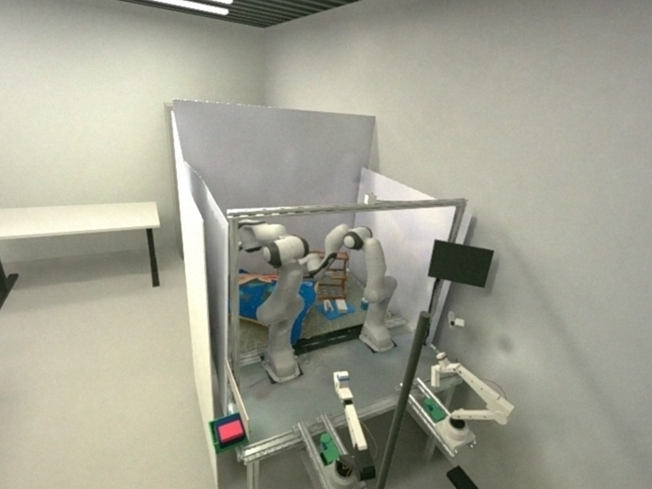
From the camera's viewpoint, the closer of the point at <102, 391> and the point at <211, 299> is the point at <211, 299>.
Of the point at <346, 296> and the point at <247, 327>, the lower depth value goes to the point at <247, 327>.
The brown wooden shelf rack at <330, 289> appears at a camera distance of 2.5 m.
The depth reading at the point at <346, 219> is 2.7 m.
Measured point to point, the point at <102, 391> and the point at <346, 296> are 1.9 m apart.
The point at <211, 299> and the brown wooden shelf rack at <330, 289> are 0.9 m apart.
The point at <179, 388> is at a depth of 2.5 m.
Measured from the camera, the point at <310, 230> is 2.6 m away.
